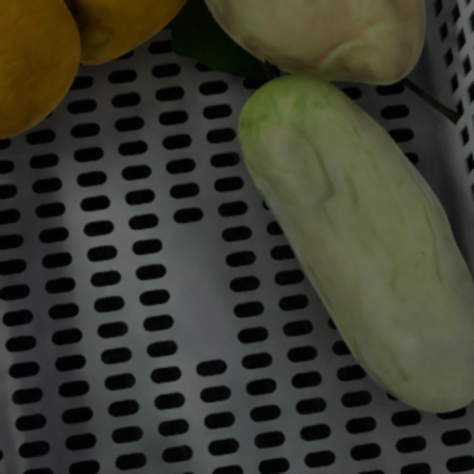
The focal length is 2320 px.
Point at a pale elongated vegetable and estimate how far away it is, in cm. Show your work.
Position in the image: (363, 226)
Endpoints: (266, 59), (469, 402)
Size in pixels = √((469 − 266)² + (402 − 59)²) = 399 px
Actual size ≈ 14.2 cm
Distance from the camera = focal length × actual size / size in pixels = 2320 × 14.2 / 399 = 82.6 cm
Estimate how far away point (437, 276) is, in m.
0.775
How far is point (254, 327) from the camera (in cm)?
80.7
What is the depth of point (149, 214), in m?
0.821
